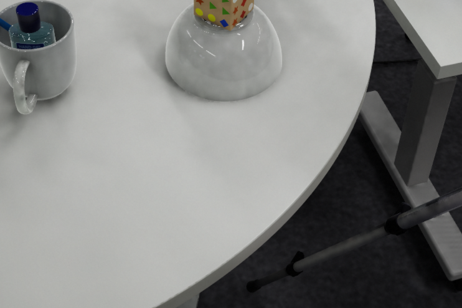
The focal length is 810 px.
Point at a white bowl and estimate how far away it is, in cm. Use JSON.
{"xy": [250, 50], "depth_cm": 99.0}
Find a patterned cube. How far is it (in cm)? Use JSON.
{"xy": [215, 5], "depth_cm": 96.5}
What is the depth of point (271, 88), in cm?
103.0
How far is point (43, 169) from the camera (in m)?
0.907
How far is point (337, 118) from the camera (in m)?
0.999
